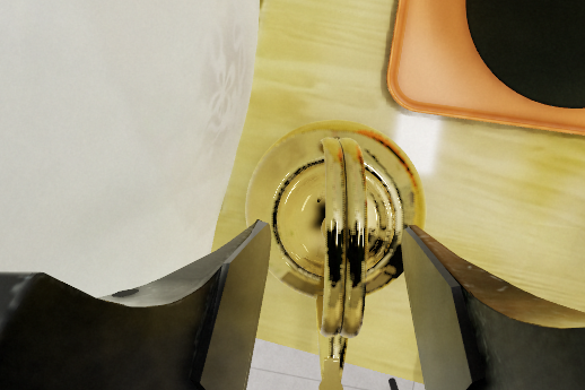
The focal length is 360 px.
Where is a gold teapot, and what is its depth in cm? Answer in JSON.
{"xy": [325, 146], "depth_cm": 18.1}
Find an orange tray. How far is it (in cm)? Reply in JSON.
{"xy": [442, 66], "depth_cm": 30.3}
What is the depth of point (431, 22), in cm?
30.2
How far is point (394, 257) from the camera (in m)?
0.231
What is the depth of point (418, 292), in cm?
12.0
